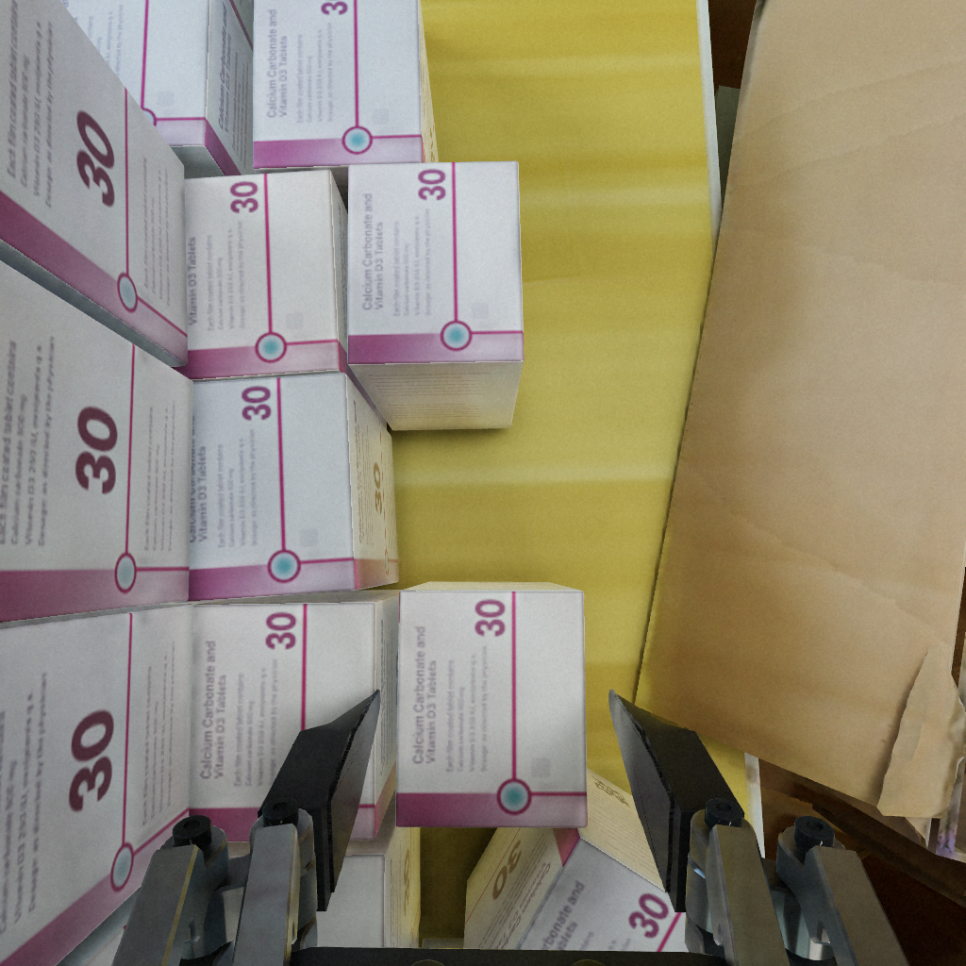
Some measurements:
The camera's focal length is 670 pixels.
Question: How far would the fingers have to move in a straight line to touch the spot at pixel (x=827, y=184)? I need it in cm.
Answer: Approximately 23 cm

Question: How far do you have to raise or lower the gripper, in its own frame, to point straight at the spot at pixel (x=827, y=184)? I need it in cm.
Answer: Up 16 cm

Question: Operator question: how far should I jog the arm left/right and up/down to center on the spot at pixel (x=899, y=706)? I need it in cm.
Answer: Right 13 cm and down 2 cm

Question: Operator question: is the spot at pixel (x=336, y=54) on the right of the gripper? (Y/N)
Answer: N

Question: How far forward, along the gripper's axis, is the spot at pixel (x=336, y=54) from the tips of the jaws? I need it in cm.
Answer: Approximately 5 cm

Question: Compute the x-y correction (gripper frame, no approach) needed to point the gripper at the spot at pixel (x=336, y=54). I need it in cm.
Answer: Left 5 cm and up 18 cm

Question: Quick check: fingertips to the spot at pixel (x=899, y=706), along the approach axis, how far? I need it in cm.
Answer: Approximately 3 cm

